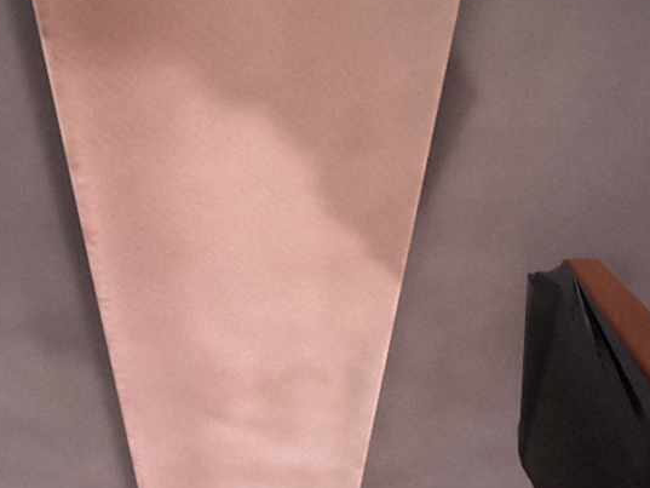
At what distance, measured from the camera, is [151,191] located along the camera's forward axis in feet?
0.284

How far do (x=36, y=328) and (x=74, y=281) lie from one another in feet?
0.050

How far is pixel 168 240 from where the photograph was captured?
92 mm

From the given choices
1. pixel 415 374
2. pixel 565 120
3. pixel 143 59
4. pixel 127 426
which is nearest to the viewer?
pixel 143 59

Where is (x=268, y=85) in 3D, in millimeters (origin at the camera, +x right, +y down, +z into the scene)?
(-6, -16, 76)

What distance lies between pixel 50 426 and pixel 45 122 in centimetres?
7.8

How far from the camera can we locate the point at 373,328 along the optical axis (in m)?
0.106

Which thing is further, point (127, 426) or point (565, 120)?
point (127, 426)

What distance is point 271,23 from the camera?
0.071 m

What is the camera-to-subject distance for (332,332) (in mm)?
107

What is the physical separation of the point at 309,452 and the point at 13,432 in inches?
2.54

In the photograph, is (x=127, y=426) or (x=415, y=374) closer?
(x=127, y=426)

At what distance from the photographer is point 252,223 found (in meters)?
0.091

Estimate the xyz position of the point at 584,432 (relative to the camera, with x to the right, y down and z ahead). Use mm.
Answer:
(25, 18, 78)

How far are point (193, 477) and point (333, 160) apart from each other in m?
0.076

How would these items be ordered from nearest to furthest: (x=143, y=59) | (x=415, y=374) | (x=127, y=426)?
(x=143, y=59) < (x=127, y=426) < (x=415, y=374)

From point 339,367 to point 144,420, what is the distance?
0.033 metres

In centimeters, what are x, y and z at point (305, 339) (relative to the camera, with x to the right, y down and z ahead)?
(-0.3, 1.3, 10.8)

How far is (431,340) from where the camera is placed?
13.6 centimetres

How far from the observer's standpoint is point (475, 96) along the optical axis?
0.098 metres

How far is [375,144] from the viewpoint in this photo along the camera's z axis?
0.083 metres

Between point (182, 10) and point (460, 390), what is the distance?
9.9cm

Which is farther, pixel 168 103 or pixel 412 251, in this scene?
pixel 412 251
